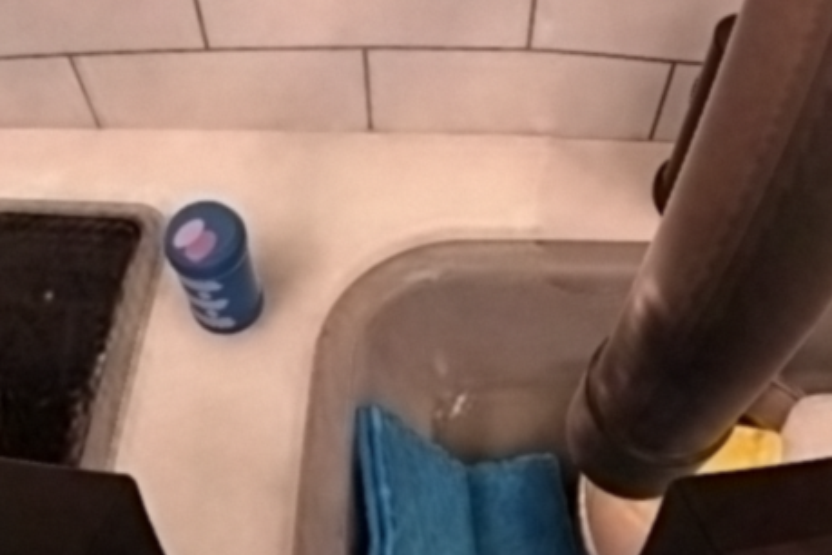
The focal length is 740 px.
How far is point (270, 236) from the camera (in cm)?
22.4
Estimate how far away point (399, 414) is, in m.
0.22
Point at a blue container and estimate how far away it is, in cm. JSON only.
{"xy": [220, 245], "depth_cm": 17.6}
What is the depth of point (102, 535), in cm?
4.3
